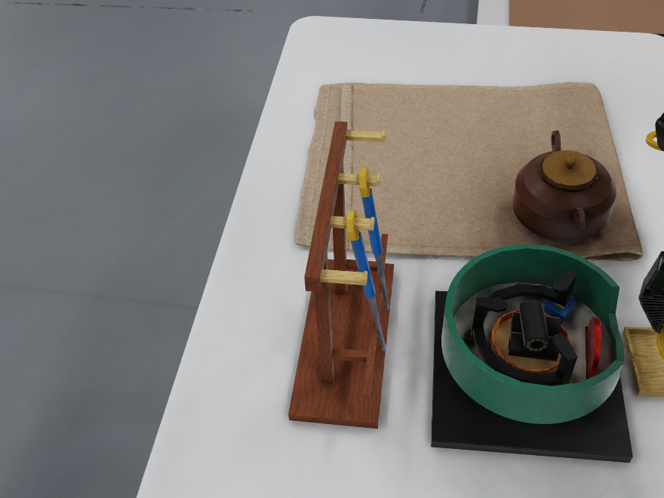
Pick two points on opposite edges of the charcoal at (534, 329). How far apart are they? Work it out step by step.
Actual size ≈ 5.1 cm
Opposite edges: (530, 299), (537, 351)
Size in the image = √((537 − 530)² + (351 − 299)²) = 52 px
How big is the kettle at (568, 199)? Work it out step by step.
Actual size ≈ 11.8 cm
Opposite edges: (524, 165), (604, 227)
Size in the image = √((604 − 524)² + (227 − 165)²) = 101 px
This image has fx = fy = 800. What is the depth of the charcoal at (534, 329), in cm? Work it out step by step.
Depth = focal length × actual size / size in the image = 800 × 5.1 / 52 = 78.5 cm
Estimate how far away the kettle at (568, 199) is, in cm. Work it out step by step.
Depth = focal length × actual size / size in the image = 800 × 11.8 / 101 = 93.5 cm
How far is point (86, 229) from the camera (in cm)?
212.2
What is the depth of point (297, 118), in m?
1.143
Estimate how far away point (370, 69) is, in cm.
121.5
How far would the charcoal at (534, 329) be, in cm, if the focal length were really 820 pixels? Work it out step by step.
Depth = focal length × actual size / size in the image = 820 × 5.1 / 52 = 80.4 cm
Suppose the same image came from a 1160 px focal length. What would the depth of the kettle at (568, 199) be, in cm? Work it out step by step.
Depth = focal length × actual size / size in the image = 1160 × 11.8 / 101 = 135.5 cm
